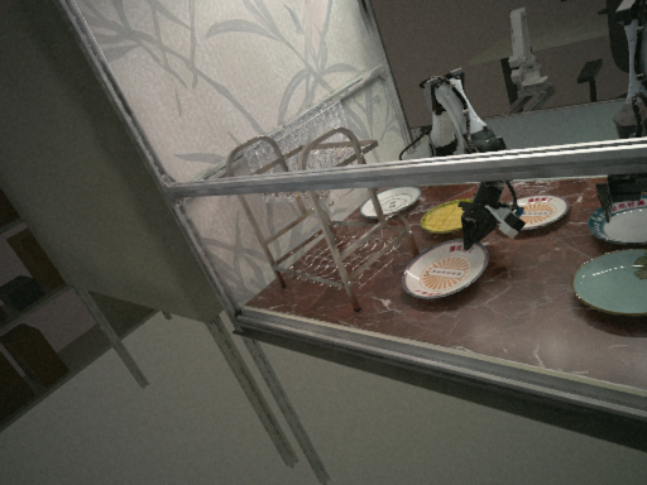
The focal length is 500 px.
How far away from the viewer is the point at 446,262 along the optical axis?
3.910 feet

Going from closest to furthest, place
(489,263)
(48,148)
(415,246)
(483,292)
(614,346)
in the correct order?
(614,346), (483,292), (489,263), (415,246), (48,148)

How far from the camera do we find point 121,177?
4.454 ft

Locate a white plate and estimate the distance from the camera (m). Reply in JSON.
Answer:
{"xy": [439, 269], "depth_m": 1.182}

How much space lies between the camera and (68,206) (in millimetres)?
1770

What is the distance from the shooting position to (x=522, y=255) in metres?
1.136

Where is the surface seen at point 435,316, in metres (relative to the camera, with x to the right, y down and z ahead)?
(0.235, 0.156, 1.058)

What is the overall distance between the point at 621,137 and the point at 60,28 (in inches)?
50.95

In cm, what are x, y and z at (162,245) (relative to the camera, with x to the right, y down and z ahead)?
(-46.1, 0.9, 143.8)

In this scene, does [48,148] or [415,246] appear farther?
[48,148]

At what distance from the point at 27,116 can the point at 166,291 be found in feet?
2.242

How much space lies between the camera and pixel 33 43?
125.3 centimetres

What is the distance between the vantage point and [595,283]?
0.955 metres

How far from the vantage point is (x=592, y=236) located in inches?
43.45

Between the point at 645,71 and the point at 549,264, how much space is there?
1.439 feet

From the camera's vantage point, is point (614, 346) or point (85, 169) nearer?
point (614, 346)

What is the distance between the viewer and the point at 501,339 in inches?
36.57

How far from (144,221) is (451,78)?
3.004ft
